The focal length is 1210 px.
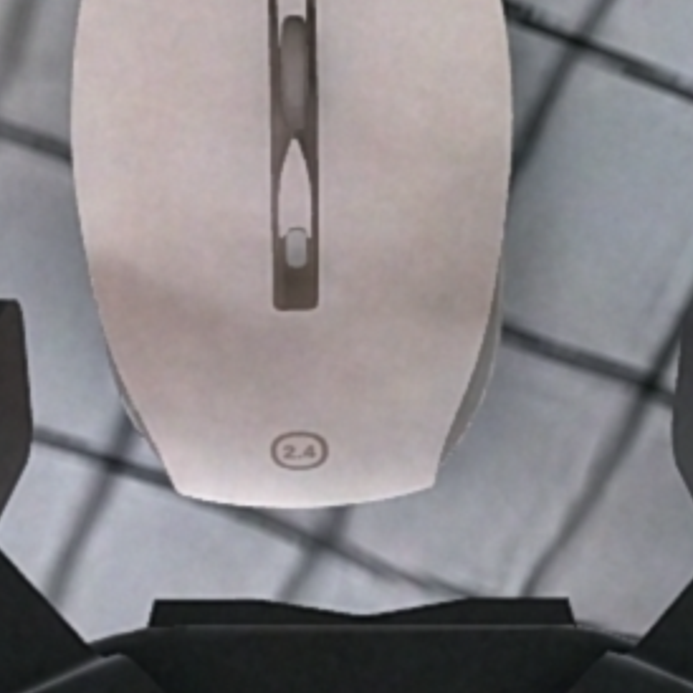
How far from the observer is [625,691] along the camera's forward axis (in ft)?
0.223

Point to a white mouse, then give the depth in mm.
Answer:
(213, 218), 157 mm

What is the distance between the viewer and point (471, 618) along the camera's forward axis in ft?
0.294

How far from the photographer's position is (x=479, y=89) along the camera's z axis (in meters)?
0.160

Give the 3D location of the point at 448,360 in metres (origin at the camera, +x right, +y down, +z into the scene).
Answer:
(0.014, 0.002, 0.167)

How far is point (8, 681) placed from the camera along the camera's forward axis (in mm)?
73

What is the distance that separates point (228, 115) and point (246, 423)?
42 millimetres

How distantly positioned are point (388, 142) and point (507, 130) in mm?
19

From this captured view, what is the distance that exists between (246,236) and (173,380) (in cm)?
2.3

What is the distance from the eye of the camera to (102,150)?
0.161 meters

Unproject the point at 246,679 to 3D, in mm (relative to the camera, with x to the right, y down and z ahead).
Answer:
(-7, 22, 82)

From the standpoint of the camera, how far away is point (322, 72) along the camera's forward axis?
153 millimetres

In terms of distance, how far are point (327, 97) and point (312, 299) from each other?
0.026 meters

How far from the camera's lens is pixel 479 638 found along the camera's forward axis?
0.086m

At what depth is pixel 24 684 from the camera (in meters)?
0.073
